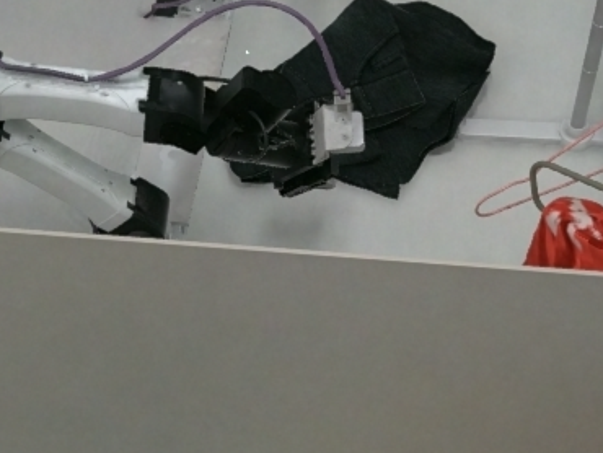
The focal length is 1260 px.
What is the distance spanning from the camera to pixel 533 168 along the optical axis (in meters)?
1.355

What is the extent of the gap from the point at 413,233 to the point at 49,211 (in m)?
0.511

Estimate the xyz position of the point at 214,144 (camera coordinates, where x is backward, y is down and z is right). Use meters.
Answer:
(-1.445, -0.095, -0.100)

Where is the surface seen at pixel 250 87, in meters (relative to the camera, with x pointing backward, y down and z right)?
(-1.380, -0.153, -0.056)

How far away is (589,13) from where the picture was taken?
2002 mm

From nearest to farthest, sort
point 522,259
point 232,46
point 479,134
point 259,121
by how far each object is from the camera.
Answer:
point 259,121 < point 522,259 < point 479,134 < point 232,46

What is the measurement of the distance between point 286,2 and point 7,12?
453 mm

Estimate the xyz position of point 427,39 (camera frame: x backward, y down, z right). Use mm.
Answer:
(-1863, -277, 187)

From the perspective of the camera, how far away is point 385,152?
1.823 meters

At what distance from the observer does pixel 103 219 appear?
155.4 cm

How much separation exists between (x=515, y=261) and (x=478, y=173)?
0.525ft

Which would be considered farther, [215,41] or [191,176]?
[215,41]

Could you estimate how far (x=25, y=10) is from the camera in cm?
203.1

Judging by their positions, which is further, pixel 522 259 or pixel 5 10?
pixel 5 10

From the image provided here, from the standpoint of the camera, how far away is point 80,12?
6.646ft

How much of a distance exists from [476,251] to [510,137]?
206 mm

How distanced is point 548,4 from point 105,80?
2.924ft

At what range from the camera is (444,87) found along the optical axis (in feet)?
6.165

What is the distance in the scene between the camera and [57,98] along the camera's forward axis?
1.391 metres

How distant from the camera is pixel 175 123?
1.398m

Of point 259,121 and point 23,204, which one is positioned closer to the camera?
point 259,121

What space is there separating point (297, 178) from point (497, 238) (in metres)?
0.354

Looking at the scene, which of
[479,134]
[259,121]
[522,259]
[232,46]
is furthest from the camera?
[232,46]
